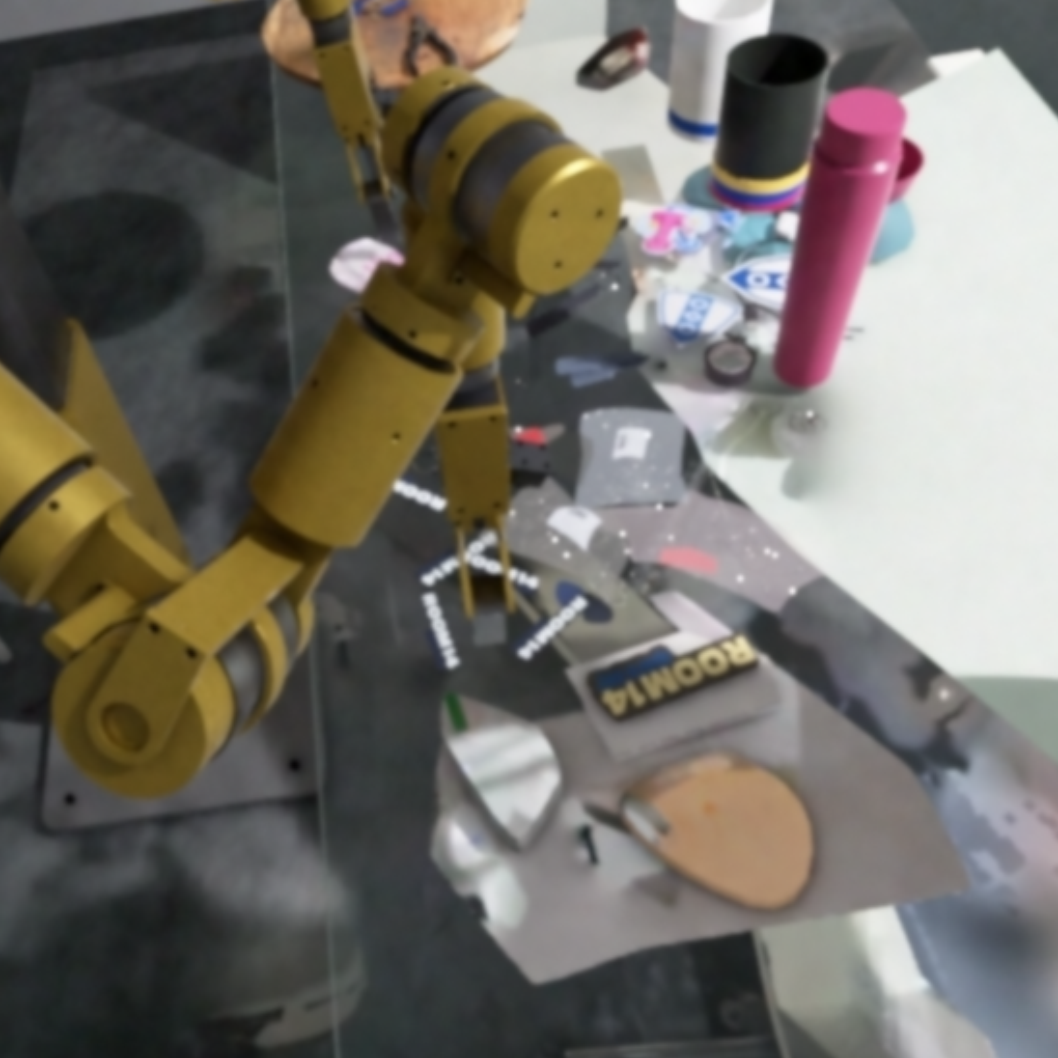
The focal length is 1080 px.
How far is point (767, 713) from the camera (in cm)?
85.5
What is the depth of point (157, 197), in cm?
264.2
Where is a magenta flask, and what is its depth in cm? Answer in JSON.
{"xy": [809, 302], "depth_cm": 96.2}
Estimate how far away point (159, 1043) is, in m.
1.49
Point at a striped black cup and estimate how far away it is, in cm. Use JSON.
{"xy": [765, 103], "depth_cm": 109.9}
